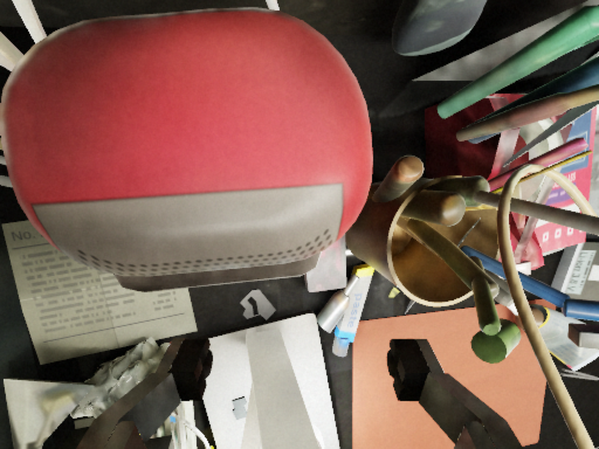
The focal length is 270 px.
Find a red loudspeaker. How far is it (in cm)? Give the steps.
Pixel: (125, 109)
Edges: (7, 167), (370, 129)
Apparent span = sqrt((370 - 7)^2 + (167 - 129)^2) = 365 px
Real span ≈ 11.0 cm
Distance = focal length * real span / apparent span = 270 * 11.0 / 365 = 8.1 cm
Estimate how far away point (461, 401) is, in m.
0.091
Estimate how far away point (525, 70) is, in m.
0.157
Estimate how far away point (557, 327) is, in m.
0.309
